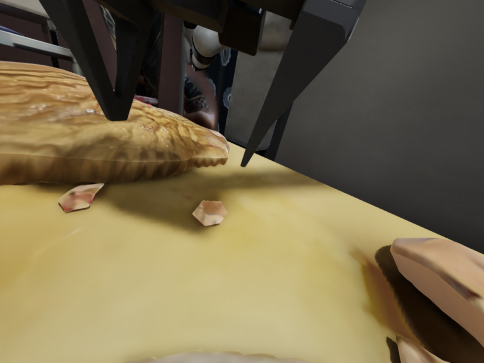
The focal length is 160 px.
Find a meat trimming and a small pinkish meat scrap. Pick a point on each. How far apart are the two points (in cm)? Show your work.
Meat trimming: pixel (441, 276), depth ≈ 10.2 cm
Small pinkish meat scrap: pixel (213, 212), depth ≈ 14.8 cm
Gap in the image plane ≈ 15.6 cm
Depth gap = 14.8 - 10.2 = 4.6 cm
Distance = √(gap in the image plane² + depth gap²) = √(15.6² + 4.6²) = 16.3 cm
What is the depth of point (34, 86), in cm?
17.8
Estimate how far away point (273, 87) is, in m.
0.071
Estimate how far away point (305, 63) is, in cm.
6.3
